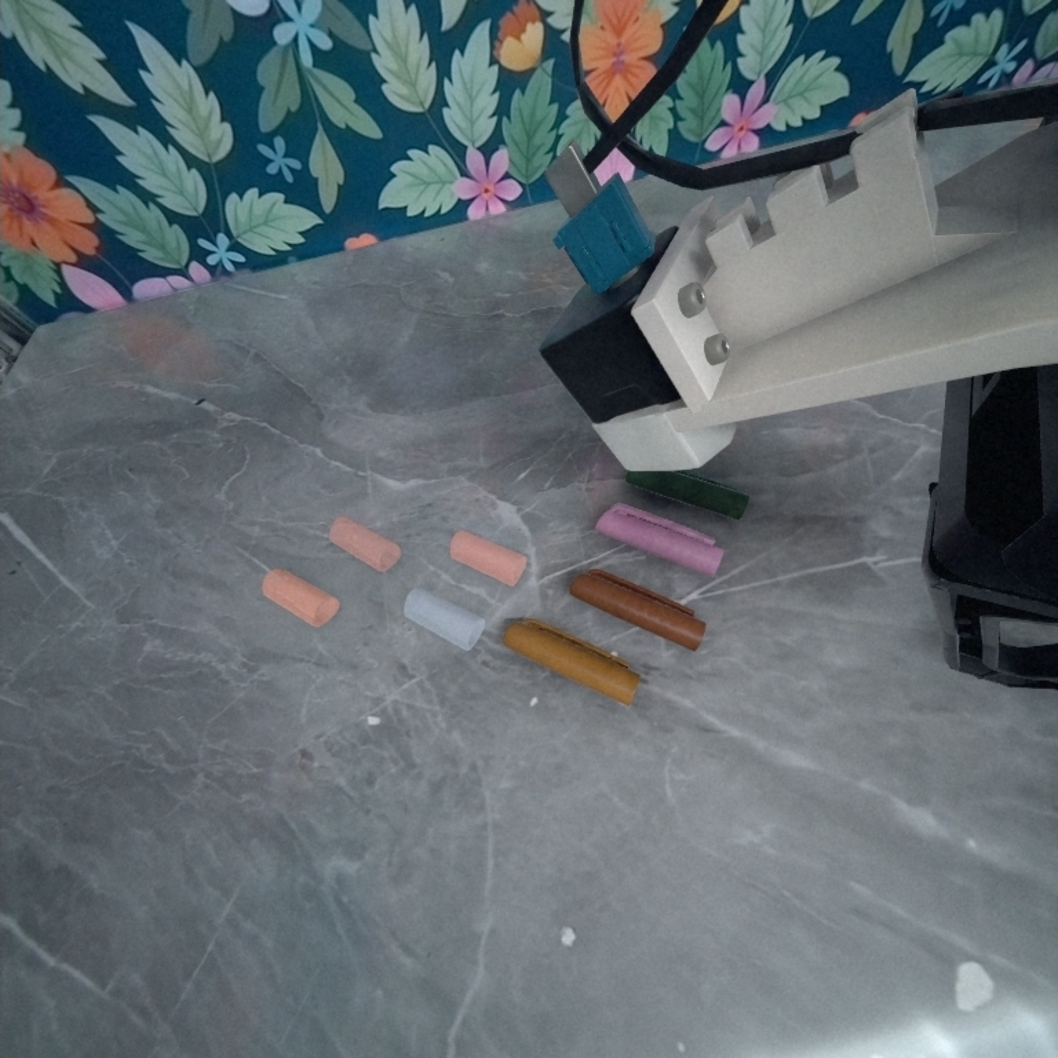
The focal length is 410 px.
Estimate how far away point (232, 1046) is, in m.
0.134
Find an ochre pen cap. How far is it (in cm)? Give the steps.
Pixel: (542, 638)
Edges: (508, 626), (636, 688)
Span in the image = sqrt((636 - 508)^2 + (688 - 626)^2) = 142 px
Real span: about 5.7 cm
Distance from the camera = focal length * real span / span in the image = 410 * 5.7 / 142 = 16.5 cm
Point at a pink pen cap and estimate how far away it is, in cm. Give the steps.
Pixel: (685, 546)
Edges: (603, 515), (720, 559)
Span in the image = sqrt((720 - 603)^2 + (559 - 515)^2) = 125 px
Real span: about 5.5 cm
Distance from the camera = focal length * real span / span in the image = 410 * 5.5 / 125 = 18.0 cm
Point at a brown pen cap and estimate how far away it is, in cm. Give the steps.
Pixel: (606, 594)
Edges: (575, 578), (703, 635)
Span in the image = sqrt((703 - 575)^2 + (635 - 578)^2) = 140 px
Real span: about 5.7 cm
Distance from the camera = focal length * real span / span in the image = 410 * 5.7 / 140 = 16.7 cm
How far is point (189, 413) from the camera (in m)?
0.291
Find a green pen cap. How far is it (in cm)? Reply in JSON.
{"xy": [664, 482], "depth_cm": 20.4}
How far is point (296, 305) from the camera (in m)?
0.342
